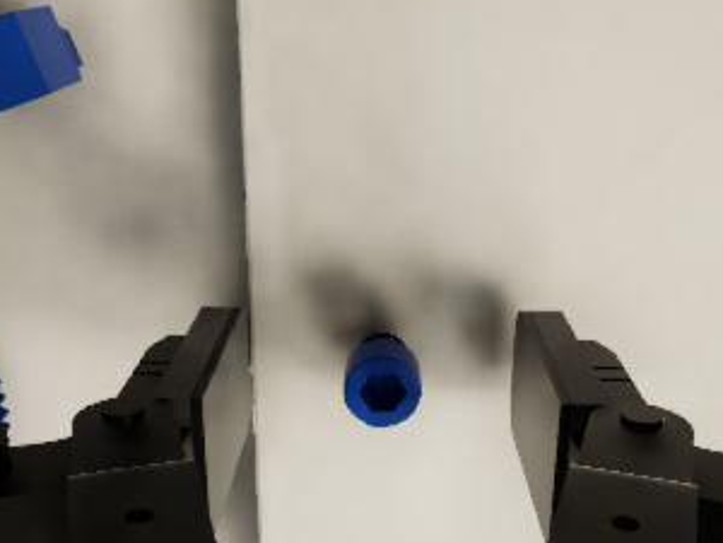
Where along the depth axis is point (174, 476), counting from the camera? The estimated depth of point (174, 476) from the camera is 89 mm.
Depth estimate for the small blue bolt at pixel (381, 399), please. The small blue bolt at pixel (381, 399) has a depth from the camera of 155 mm.
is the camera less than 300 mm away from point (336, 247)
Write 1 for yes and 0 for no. 1
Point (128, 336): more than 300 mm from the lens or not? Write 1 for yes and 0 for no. 0
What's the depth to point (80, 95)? Point (80, 95) appears at a camera distance of 165 mm.
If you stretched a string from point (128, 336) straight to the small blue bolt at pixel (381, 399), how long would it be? A straight line from point (128, 336) to the small blue bolt at pixel (381, 399) would be 54 mm long.
